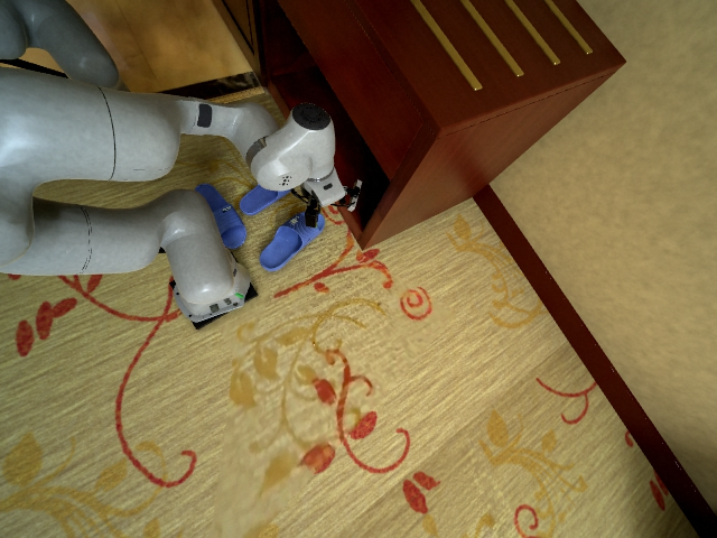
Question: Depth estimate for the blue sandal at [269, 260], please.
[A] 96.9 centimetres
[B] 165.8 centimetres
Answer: A

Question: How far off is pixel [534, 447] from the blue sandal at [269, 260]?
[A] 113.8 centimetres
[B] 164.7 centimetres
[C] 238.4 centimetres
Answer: A

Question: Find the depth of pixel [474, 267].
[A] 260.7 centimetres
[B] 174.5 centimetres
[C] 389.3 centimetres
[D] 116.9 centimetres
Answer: D

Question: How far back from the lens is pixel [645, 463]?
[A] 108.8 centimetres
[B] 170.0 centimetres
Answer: A

